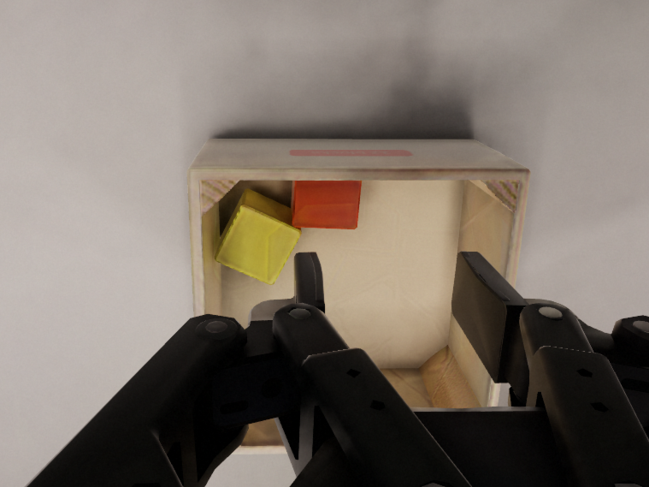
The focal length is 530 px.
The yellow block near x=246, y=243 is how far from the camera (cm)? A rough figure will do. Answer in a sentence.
The estimated depth of the yellow block near x=246, y=243 from the camera is 24 centimeters.
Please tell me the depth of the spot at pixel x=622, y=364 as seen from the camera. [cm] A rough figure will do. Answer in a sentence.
The spot at pixel x=622, y=364 lies at roughly 12 centimeters from the camera.
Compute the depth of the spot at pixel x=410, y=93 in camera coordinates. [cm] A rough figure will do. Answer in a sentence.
From the viewpoint of this photo, the spot at pixel x=410, y=93 is 25 centimeters away.
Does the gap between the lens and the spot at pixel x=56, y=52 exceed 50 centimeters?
no
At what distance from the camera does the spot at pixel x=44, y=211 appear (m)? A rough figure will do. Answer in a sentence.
The spot at pixel x=44, y=211 appears at a camera distance of 0.26 meters.
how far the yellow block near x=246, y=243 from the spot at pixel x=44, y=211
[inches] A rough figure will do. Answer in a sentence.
The distance separating the yellow block near x=246, y=243 and the spot at pixel x=44, y=211 is roughly 4 inches.
